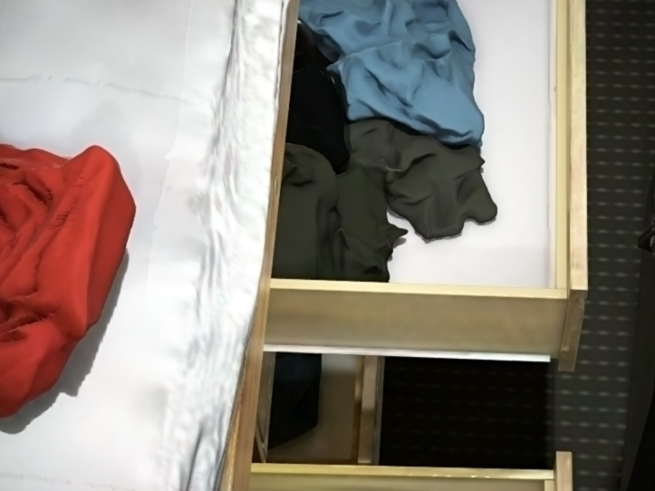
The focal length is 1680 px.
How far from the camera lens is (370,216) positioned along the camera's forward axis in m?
1.976

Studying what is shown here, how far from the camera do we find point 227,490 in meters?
1.463

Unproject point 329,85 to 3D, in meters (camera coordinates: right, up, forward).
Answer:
(0.002, 0.193, 2.032)

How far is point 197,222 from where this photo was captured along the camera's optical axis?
1378 mm

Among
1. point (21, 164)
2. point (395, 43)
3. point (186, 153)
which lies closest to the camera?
point (21, 164)

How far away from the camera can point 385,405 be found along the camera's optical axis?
252.1 centimetres

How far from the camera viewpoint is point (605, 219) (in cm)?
265.6

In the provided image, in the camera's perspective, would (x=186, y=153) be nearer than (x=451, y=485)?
Yes

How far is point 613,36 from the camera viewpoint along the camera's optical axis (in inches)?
111.32

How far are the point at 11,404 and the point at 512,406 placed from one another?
4.573 ft

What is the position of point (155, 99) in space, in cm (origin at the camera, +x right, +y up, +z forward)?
(-14.4, 12.2, 140.5)

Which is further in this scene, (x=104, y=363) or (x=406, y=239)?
(x=406, y=239)

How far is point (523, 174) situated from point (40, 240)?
929 millimetres

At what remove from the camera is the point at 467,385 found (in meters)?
2.530

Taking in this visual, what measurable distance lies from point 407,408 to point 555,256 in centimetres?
73.4

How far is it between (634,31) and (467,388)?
718 mm

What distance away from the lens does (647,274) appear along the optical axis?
240.3 cm
